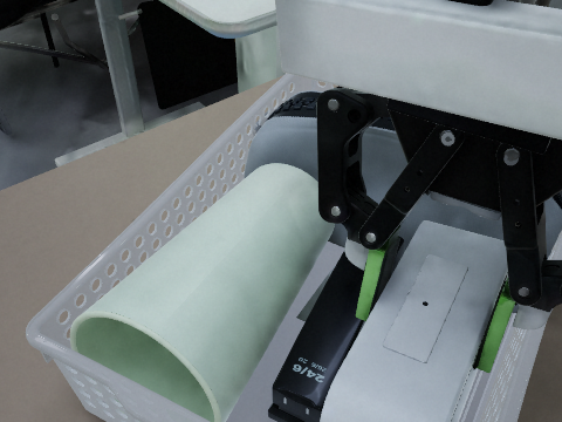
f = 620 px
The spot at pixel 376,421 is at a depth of 0.24m.
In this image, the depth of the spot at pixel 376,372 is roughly 0.26m.
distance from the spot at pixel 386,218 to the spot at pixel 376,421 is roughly 0.08m
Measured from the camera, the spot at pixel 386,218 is 0.27m away.
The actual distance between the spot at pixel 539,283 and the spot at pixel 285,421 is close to 0.15m.
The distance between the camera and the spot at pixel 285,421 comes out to 0.32m.
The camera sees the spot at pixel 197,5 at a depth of 0.71m.
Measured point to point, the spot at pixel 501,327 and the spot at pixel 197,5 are 0.57m apart.
